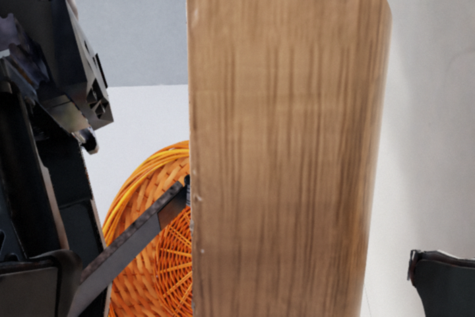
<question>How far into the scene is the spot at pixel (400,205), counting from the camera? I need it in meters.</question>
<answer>0.25</answer>
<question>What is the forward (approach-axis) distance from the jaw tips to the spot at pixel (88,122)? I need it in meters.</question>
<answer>0.08</answer>
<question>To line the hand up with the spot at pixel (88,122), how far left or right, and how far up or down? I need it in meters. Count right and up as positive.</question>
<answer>-0.05, +0.01</answer>
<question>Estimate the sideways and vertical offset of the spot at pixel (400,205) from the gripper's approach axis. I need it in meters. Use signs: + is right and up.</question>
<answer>+0.09, -0.04</answer>
